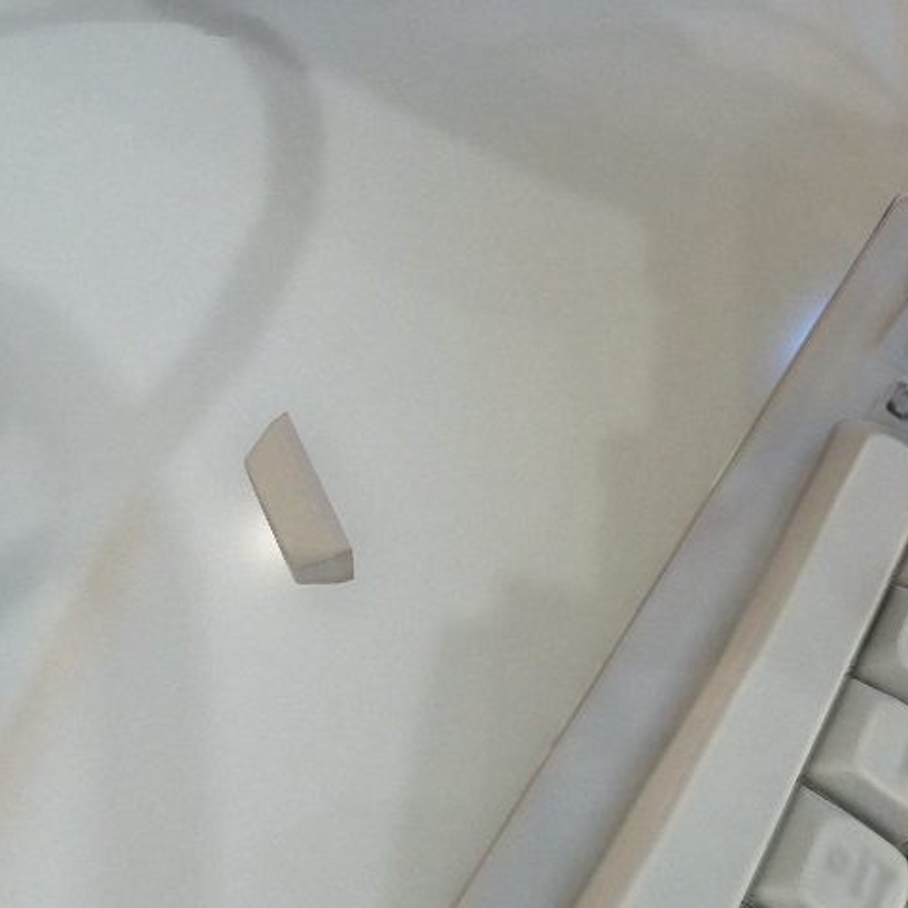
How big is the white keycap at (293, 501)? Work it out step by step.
True size ≈ 2.5 cm
Opposite edges: (262, 435), (332, 584)
Size in the image = √((332 - 262)² + (584 - 435)²) = 165 px
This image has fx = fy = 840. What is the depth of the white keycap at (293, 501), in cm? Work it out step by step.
Distance from the camera = focal length × true size / size in the image = 840 × 2.5 / 165 = 12.7 cm
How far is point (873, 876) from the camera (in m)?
0.11
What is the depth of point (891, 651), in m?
0.13
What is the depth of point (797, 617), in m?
0.13
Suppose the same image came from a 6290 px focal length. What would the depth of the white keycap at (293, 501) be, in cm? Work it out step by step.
Distance from the camera = focal length × true size / size in the image = 6290 × 2.5 / 165 = 95.3 cm
